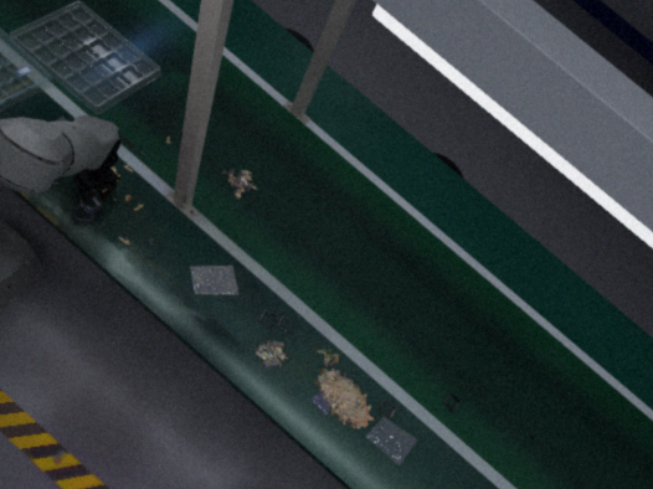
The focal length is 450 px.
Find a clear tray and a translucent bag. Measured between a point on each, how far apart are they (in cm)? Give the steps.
Clear tray: pixel (76, 58), depth ≈ 154.8 cm
Translucent bag: pixel (224, 274), depth ≈ 139.7 cm
Difference in the image plane ≈ 90.9 cm
Depth difference = 154.8 - 139.7 = 15.1 cm
Straight-line distance = √(difference in the image plane² + depth difference²) = √(90.9² + 15.1²) = 92.1 cm
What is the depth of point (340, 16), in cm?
136.4
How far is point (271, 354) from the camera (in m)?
1.336
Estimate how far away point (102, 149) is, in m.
1.044
